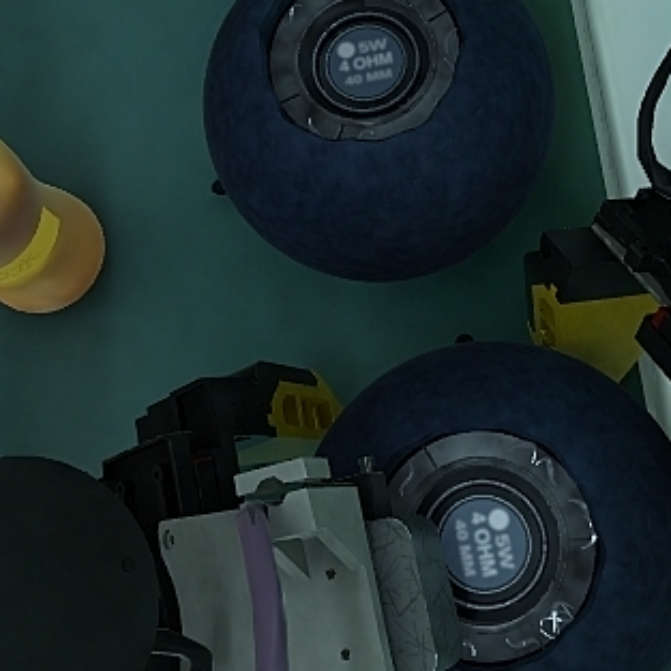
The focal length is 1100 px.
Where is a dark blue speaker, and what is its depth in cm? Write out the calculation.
Location: (359, 172)
Endpoints: (204, 105), (555, 105)
Span in pixels = 555 - 204 = 351 px
Real span ≈ 12.2 cm
Depth = focal length * real span / span in pixels = 1100 * 12.2 / 351 = 38.2 cm
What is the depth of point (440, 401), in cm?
32.4
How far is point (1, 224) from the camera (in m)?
0.38
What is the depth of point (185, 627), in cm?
30.9
